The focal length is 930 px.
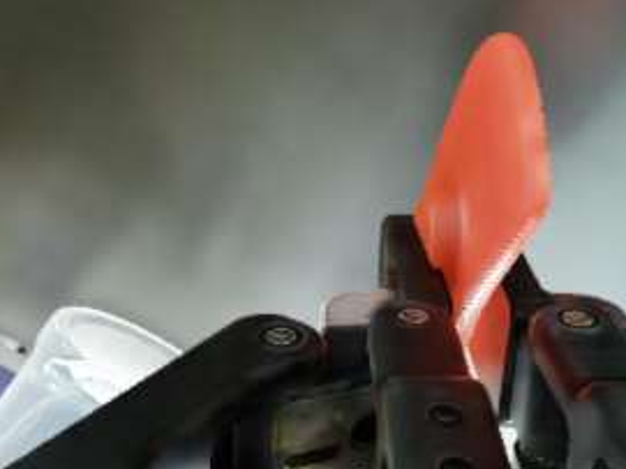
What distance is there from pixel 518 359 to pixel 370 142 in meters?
0.07

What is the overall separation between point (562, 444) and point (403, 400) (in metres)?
0.04

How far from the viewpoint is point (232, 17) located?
0.18 meters

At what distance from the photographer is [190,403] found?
106 millimetres

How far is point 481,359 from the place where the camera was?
0.506 ft

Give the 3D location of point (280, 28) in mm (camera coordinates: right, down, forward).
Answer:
(-6, -39, 176)

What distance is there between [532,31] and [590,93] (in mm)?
15

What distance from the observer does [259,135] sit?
207 mm

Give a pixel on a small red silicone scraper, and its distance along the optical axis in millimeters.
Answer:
[504,188], 122 millimeters

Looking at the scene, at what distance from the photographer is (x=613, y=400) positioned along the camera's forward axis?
101 mm

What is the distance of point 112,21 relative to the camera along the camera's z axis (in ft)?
0.65

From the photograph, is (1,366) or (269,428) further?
(1,366)

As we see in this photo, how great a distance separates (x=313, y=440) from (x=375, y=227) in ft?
0.32

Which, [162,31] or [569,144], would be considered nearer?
[569,144]

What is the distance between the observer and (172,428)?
0.10 meters

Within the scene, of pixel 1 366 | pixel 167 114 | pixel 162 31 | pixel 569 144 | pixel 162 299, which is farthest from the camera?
pixel 1 366

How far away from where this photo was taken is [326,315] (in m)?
0.14

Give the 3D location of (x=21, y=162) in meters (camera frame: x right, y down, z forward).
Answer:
(-0.087, -0.021, 0.278)
